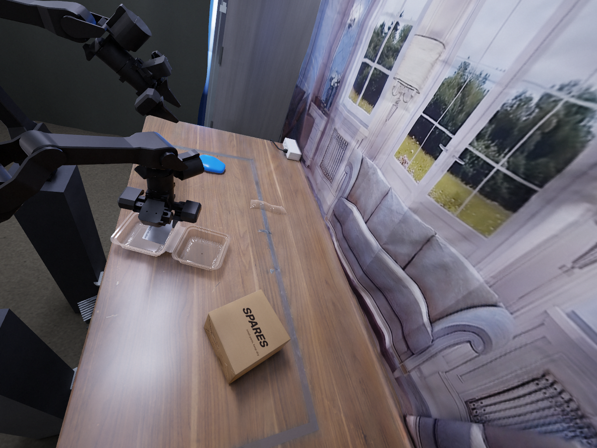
Compare the spot at pixel (328, 34) with the spot at pixel (356, 260): which one is closer to the camera? -> The spot at pixel (356, 260).
How far apart, point to point, are the white power outlet box at (292, 154) and the brown cardboard packing box at (229, 329)? -> 96.0 cm.
Is the spot at pixel (334, 54) or is the white power outlet box at (292, 154) the farther one from the camera? -> The white power outlet box at (292, 154).
How far away does the blue case at (212, 161) sit from the point where this was shot? -> 103.1 cm.
How far does the spot at pixel (334, 54) sit from the clear plastic packet at (263, 206)? -> 69.9 cm.
How much distance separates the camera from the brown cardboard packing box at (229, 329)? -> 57.1 cm.
From where the camera is, is the clear plastic packet at (263, 206) the more distant one compared to the spot at pixel (552, 430)? Write 1 for yes and 0 for no. -> 1
